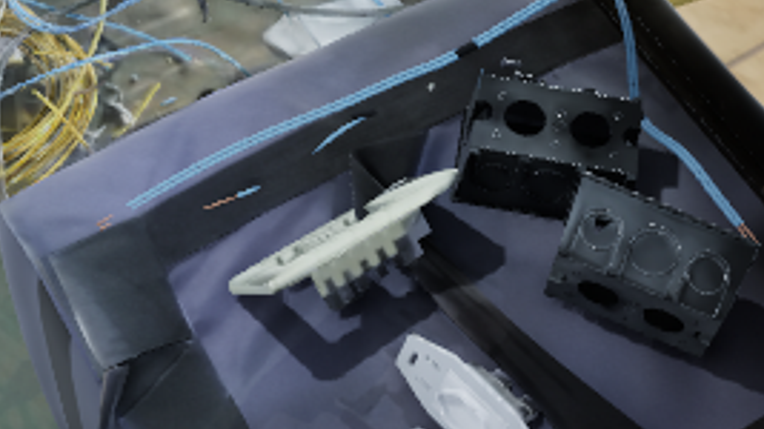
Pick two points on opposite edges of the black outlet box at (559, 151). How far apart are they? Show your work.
Actual size ≈ 10.0 cm
Edge pixels: (461, 134), (637, 165)
Size in pixels = sqrt((637 - 461)^2 + (165 - 134)^2) = 179 px
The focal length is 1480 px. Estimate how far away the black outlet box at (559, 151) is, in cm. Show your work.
Distance = focal length * actual size / size in pixels = 1480 * 10.0 / 179 = 82.7 cm
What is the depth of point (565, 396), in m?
0.76
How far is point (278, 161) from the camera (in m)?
0.81
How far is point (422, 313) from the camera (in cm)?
77.4
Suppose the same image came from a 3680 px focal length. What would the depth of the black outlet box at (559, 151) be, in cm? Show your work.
Distance = focal length * actual size / size in pixels = 3680 * 10.0 / 179 = 205.6 cm
